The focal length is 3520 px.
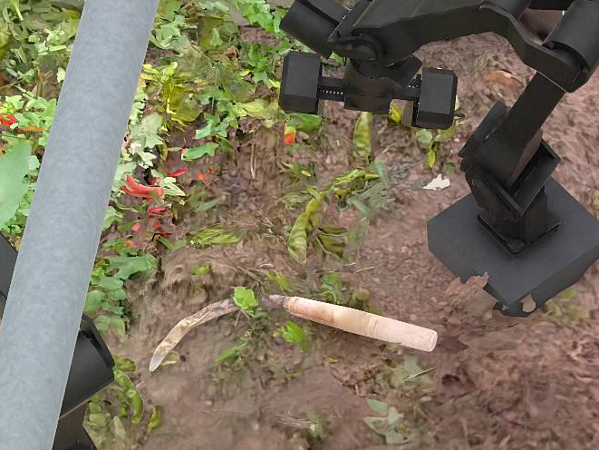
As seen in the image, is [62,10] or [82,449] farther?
[62,10]

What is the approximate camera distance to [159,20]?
153.16 inches

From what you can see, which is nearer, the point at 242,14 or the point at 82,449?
the point at 82,449

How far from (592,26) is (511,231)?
1.202ft

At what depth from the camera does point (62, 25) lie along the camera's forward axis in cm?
394.6

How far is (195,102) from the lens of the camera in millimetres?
3832

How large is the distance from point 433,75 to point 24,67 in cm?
49.1

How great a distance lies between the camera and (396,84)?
3.621 metres

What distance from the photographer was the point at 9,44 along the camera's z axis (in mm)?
3911

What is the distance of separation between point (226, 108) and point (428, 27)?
0.388m

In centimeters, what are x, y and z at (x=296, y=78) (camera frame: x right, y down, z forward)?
(-0.3, -15.5, 372.7)

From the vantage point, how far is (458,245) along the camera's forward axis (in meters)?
3.730

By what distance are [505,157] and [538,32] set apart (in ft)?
1.049

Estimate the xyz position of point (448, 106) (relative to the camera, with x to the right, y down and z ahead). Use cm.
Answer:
(15.7, -12.5, 372.7)

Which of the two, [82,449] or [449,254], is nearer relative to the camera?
[82,449]

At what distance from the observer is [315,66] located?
3732 millimetres

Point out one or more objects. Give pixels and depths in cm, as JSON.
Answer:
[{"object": "curved green pepper", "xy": [313, 214], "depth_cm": 381.3}, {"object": "pale wooden handle", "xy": [357, 319], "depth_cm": 370.9}]

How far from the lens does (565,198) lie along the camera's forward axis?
3.756 m
